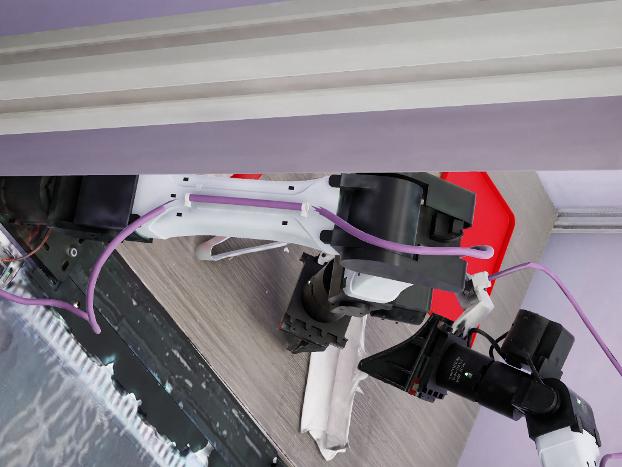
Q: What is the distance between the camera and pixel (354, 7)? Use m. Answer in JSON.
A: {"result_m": 0.66}
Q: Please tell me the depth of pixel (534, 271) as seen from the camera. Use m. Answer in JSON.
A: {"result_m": 2.29}
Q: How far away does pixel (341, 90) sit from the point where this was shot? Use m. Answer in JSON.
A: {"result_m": 0.66}
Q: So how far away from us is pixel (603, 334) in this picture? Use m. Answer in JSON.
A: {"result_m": 2.21}
